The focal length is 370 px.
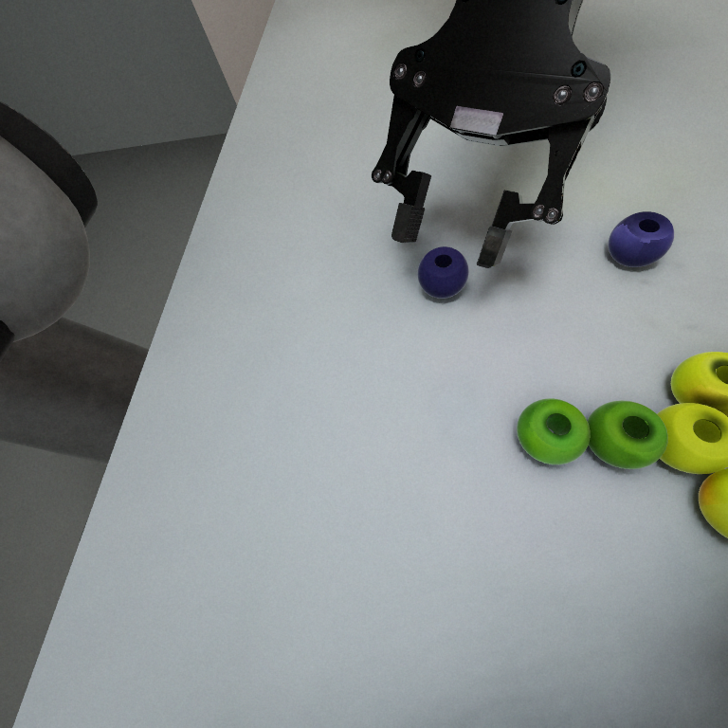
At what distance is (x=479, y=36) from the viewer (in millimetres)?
146

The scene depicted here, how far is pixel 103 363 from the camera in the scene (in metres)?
0.46

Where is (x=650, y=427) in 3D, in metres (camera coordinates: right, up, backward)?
(0.114, -0.025, -0.146)

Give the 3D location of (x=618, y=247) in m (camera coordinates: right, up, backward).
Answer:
(0.136, 0.062, -0.196)

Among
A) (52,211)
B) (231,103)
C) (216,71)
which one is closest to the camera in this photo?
(52,211)

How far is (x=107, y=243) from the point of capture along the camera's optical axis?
4.918 feet

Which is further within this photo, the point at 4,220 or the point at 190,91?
the point at 190,91

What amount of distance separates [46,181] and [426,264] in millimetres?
239

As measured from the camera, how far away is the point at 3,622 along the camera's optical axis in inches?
34.87

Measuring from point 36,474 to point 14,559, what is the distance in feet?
0.72

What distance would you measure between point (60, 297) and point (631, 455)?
1.072 ft

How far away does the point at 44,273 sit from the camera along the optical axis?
220 mm

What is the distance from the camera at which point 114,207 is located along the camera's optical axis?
5.278 ft

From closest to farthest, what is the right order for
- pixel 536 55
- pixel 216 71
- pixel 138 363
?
pixel 536 55, pixel 138 363, pixel 216 71

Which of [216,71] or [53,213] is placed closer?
[53,213]

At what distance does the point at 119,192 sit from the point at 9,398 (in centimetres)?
165.0

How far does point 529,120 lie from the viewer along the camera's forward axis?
5.76 inches

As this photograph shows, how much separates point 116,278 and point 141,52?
92.4 centimetres

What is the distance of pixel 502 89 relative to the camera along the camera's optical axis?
14.8 cm

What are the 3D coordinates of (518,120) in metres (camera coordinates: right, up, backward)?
(0.062, 0.098, -0.148)

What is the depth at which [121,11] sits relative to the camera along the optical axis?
135.5cm

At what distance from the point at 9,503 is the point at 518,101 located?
1465 millimetres

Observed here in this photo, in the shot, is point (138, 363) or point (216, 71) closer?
point (138, 363)
